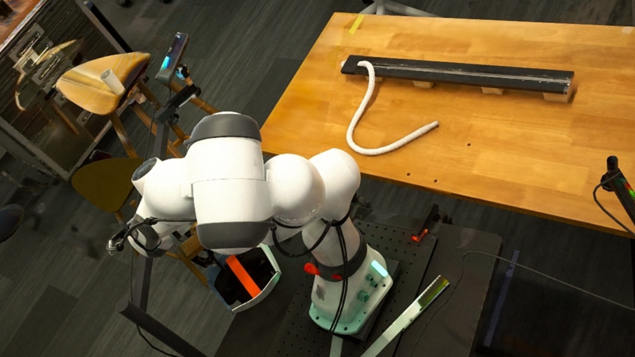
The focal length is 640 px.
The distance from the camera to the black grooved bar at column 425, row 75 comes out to 1.82 m.
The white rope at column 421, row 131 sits 1.76 m from the camera.
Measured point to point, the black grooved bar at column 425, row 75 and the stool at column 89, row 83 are 1.49 m apart.
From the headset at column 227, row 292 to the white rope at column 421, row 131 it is 0.68 m.
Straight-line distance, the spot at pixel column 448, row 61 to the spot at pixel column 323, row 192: 0.95 m.
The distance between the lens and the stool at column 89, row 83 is 2.64 m.
